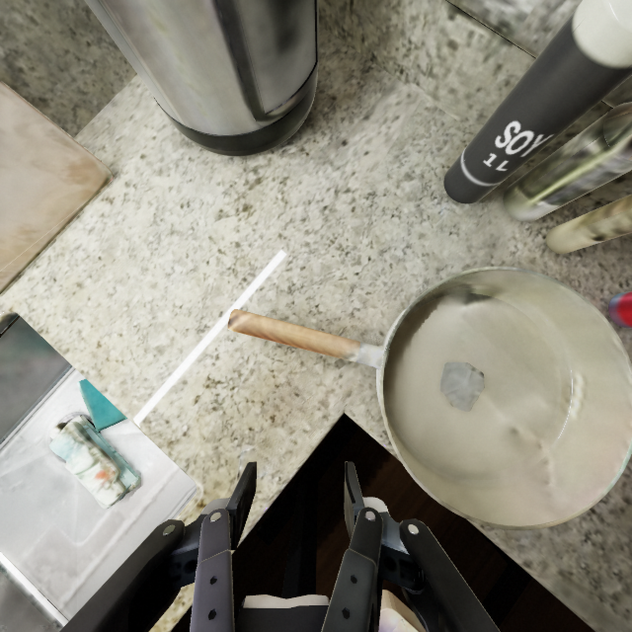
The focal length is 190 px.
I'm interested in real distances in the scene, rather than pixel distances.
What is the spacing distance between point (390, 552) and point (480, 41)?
0.492 metres

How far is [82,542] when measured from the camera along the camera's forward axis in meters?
0.406

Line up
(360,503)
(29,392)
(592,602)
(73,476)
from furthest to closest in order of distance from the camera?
1. (73,476)
2. (29,392)
3. (592,602)
4. (360,503)

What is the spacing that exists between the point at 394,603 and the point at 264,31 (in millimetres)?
706

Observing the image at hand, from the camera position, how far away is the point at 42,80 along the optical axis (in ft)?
0.841

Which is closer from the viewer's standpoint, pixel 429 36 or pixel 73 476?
pixel 429 36

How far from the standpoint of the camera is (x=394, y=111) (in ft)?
0.999

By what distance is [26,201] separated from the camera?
253 mm

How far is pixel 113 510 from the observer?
41.0cm

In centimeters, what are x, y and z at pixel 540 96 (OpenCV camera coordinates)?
(19.8, -19.4, 16.8)

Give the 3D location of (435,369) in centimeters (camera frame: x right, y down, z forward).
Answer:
(16.8, 7.5, 26.6)

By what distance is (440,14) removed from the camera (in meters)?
0.235

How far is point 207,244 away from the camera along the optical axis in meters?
0.290

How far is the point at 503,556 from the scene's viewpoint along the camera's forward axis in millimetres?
912

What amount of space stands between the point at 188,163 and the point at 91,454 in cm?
58.8

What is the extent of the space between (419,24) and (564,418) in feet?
1.829

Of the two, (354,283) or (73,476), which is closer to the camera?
(354,283)
